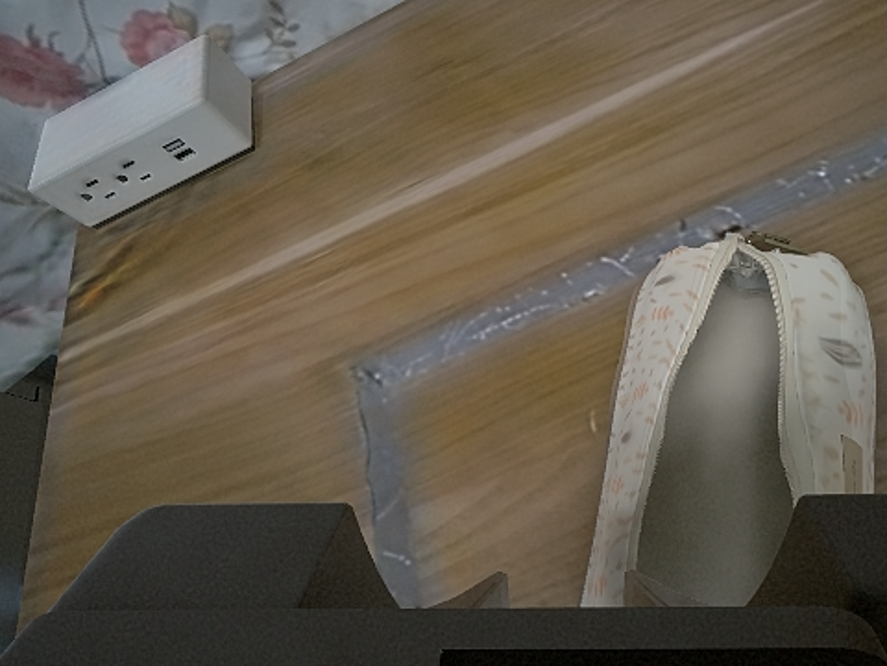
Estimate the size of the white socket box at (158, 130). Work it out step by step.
True span ≈ 15.6 cm
Edges: (39, 196), (251, 80)
Span in the image = √((251 - 39)² + (196 - 80)²) = 242 px
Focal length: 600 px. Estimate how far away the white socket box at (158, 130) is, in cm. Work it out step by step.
Depth = focal length × true span / span in the image = 600 × 15.6 / 242 = 38.7 cm
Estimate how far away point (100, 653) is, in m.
0.039
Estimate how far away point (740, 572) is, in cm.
21.4
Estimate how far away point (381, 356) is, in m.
0.305
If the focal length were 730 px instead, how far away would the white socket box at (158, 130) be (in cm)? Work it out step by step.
Depth = focal length × true span / span in the image = 730 × 15.6 / 242 = 47.1 cm
